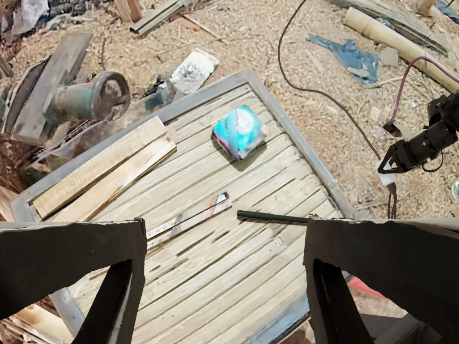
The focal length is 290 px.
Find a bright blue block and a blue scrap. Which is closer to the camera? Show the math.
Bright blue block: pixel (236, 125), depth ≈ 37.4 cm
Blue scrap: pixel (353, 63), depth ≈ 95.3 cm
Compare the depths: 37.4 < 95.3
Answer: bright blue block
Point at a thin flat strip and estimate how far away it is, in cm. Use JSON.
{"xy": [169, 234], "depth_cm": 33.8}
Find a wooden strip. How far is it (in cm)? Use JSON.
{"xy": [59, 190], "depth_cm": 32.2}
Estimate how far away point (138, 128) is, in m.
0.36
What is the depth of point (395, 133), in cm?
59.7
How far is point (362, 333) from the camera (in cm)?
5.4
